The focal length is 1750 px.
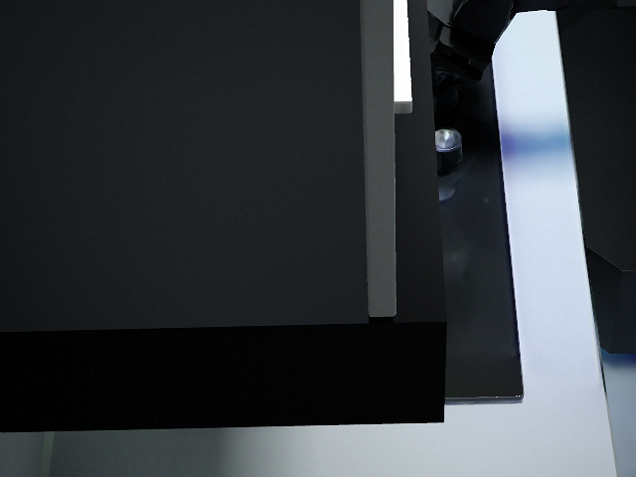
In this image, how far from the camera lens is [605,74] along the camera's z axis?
2.976 m

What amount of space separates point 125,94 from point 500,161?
1.241m

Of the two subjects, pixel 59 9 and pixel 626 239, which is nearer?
pixel 59 9

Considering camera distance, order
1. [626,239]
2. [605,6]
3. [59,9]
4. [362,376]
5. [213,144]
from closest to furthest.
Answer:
[59,9], [213,144], [362,376], [626,239], [605,6]

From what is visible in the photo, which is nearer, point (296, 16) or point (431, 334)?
point (296, 16)

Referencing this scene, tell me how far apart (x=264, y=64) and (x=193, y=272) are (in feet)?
0.535

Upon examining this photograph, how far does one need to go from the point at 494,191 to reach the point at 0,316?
1112 millimetres

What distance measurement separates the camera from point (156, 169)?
0.907 m

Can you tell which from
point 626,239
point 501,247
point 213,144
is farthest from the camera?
point 626,239

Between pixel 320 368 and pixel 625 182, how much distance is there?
1.849 meters

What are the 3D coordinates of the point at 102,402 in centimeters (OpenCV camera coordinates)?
(-13.1, 10.0, 106.1)

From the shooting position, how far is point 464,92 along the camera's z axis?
7.044 ft

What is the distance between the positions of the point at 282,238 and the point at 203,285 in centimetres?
6.0

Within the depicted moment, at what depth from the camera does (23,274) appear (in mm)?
970

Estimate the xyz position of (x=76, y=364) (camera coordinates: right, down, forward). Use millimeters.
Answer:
(-143, 74, 1032)

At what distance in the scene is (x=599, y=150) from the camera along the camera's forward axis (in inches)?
112.52

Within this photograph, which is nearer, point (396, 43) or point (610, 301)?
point (396, 43)

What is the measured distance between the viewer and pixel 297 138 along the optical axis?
0.890 m

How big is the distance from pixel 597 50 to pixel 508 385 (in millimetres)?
1292

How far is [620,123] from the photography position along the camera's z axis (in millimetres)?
2897

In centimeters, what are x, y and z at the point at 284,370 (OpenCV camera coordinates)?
(-2.0, 7.8, 103.6)

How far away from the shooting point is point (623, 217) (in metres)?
2.760

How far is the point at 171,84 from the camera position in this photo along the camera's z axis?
0.862 meters
